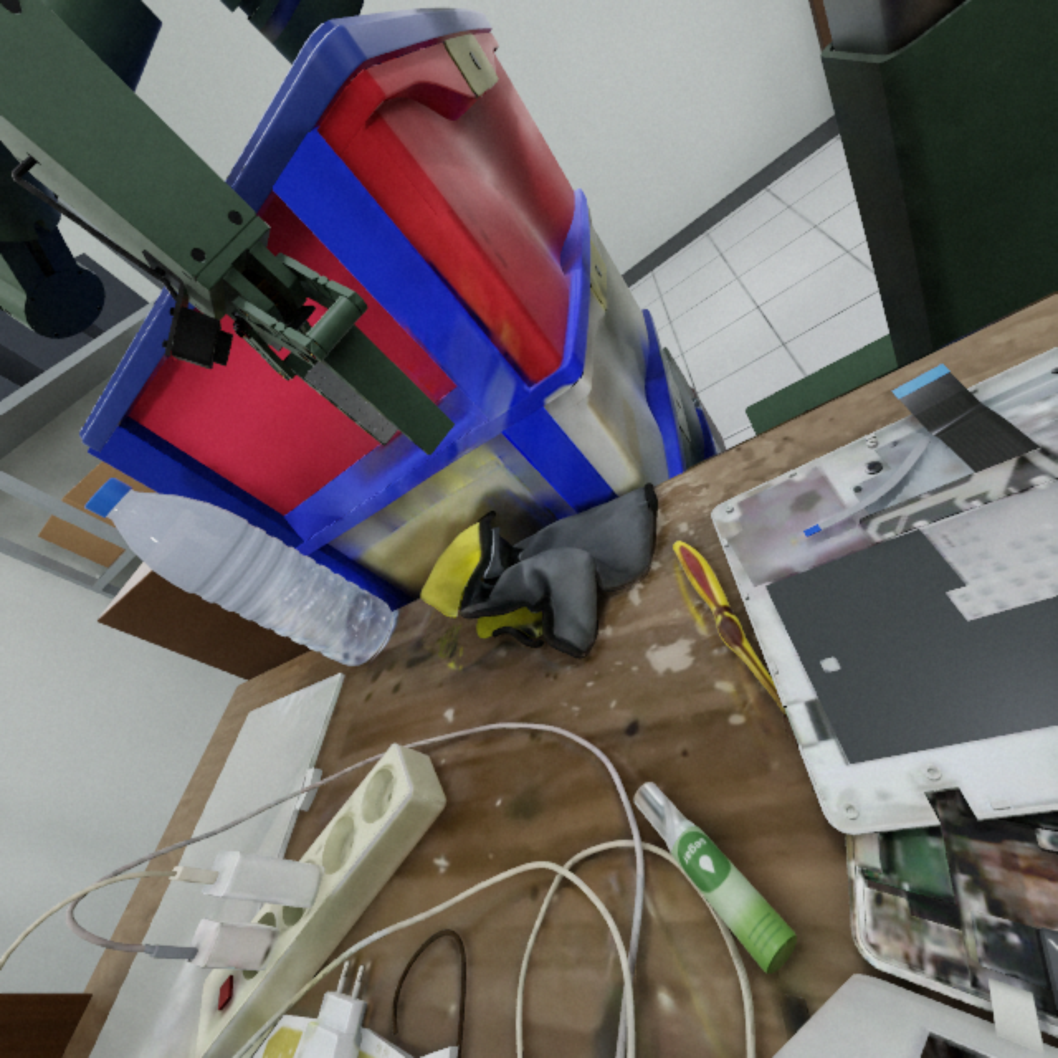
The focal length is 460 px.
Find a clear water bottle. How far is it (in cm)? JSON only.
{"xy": [220, 567], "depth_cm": 43.8}
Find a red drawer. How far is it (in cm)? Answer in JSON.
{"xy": [453, 167], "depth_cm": 33.0}
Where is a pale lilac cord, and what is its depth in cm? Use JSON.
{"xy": [638, 868], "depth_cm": 23.2}
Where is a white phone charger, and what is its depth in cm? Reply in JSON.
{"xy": [341, 1019], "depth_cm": 28.5}
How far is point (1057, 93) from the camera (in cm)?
34.1
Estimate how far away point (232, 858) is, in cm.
30.4
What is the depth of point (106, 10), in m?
0.320
